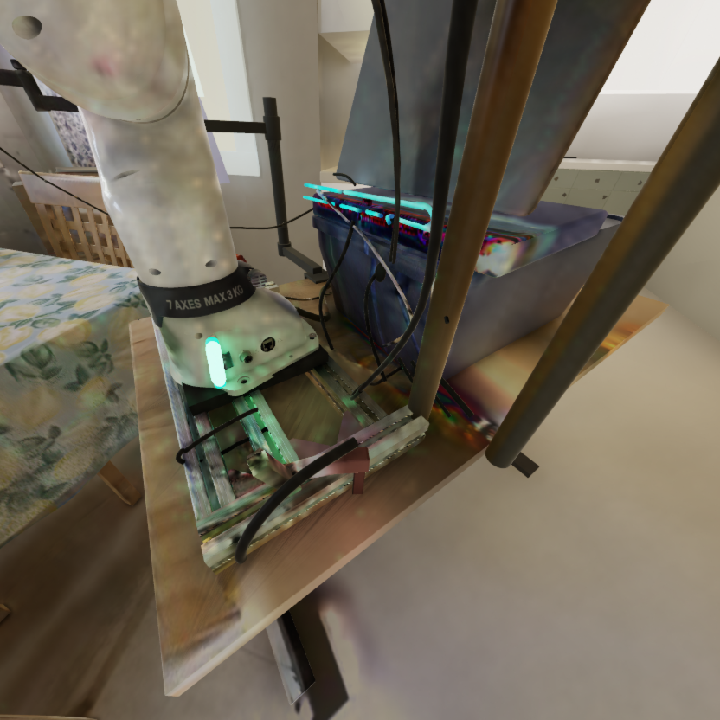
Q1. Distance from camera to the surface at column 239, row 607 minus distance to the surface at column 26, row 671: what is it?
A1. -0.409m.

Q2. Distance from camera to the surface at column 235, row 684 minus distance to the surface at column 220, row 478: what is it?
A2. 0.398m.

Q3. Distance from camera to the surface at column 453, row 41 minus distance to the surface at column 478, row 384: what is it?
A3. -0.409m.

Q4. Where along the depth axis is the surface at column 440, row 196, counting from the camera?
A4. 0.104m.

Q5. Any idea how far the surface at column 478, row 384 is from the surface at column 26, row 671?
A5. 1.287m.

